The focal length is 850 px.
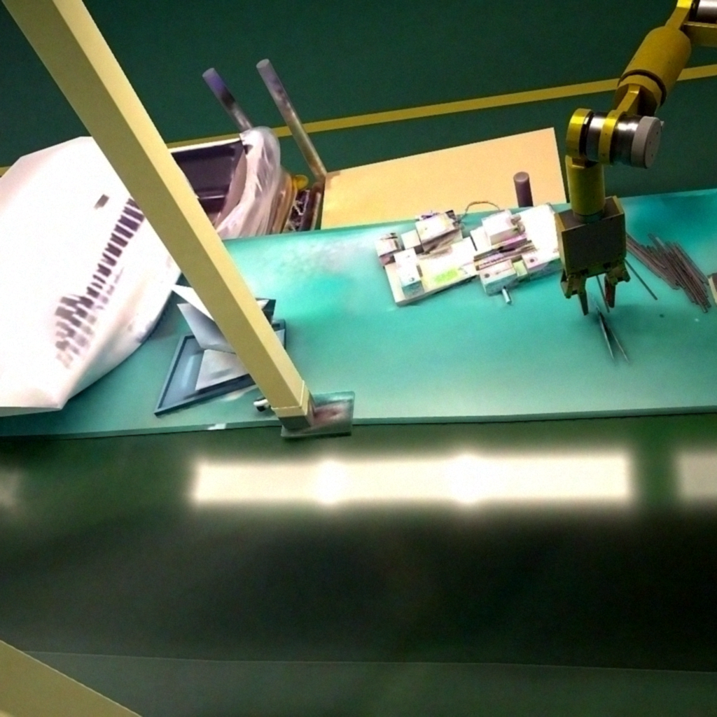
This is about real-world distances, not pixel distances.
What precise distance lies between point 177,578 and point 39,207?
78.7cm

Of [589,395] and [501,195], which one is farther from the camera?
[501,195]

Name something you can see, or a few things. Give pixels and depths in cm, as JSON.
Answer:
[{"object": "pale yellow post", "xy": [108, 99], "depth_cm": 88.5}, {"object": "white jig", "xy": [410, 274], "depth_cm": 149.6}]

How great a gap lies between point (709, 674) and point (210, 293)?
0.791 m

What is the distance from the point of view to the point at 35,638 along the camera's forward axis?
1336 mm

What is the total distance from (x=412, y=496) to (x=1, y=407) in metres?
0.702

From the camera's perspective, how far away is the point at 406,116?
3087 millimetres

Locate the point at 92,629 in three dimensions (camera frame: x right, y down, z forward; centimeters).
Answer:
(-41.0, 41.7, 131.8)

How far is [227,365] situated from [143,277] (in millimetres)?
276

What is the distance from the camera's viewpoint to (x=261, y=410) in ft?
4.775

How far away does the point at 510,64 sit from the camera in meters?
3.102

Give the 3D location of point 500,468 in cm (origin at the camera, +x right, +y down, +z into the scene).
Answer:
(21.4, 16.5, 128.8)

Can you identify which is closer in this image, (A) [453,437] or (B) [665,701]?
(B) [665,701]

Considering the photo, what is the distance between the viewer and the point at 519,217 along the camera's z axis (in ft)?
5.011

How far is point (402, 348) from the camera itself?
1.468m

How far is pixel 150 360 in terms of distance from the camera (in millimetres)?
1617

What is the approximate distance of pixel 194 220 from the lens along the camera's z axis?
1.048m
